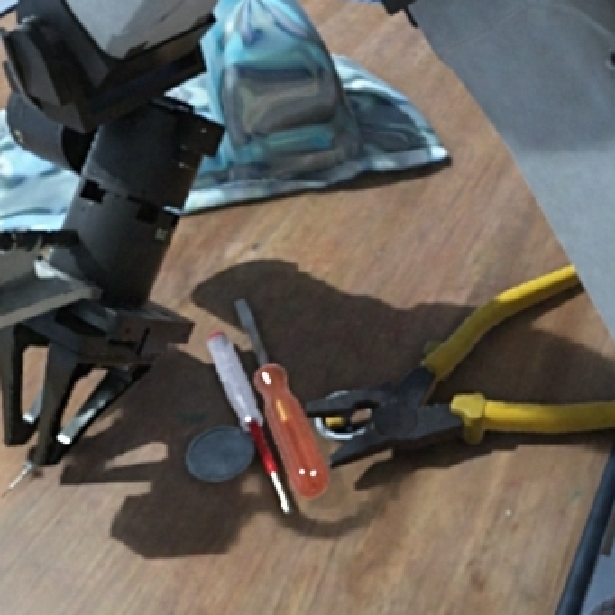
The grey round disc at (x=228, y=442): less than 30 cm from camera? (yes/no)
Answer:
no
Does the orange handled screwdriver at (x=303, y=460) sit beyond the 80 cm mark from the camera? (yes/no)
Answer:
no
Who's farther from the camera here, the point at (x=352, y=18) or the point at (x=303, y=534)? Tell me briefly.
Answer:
the point at (x=352, y=18)
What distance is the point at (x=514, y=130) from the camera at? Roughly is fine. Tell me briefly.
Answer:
Roughly 27 cm from the viewpoint.
